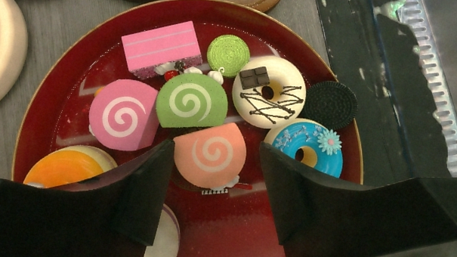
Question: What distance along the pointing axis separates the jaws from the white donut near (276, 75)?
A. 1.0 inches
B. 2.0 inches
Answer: B

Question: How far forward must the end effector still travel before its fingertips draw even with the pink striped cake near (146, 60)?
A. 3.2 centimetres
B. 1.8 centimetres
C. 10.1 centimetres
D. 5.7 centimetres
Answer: D

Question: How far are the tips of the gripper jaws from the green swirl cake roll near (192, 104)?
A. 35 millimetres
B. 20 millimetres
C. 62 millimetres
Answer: A

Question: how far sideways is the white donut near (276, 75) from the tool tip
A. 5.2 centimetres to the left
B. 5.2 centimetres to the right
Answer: B

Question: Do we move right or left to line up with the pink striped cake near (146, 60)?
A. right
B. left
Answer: B

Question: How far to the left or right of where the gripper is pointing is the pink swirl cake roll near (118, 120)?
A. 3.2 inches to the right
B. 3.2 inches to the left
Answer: B

